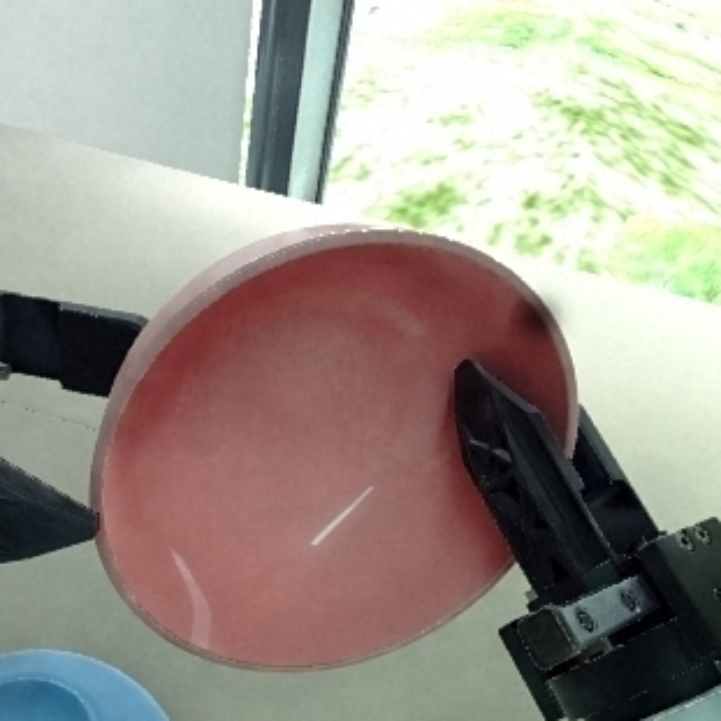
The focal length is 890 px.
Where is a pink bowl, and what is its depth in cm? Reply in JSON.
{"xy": [251, 471], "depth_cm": 28.3}
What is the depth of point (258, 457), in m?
0.282
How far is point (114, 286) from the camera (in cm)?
68.5
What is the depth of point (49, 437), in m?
0.536
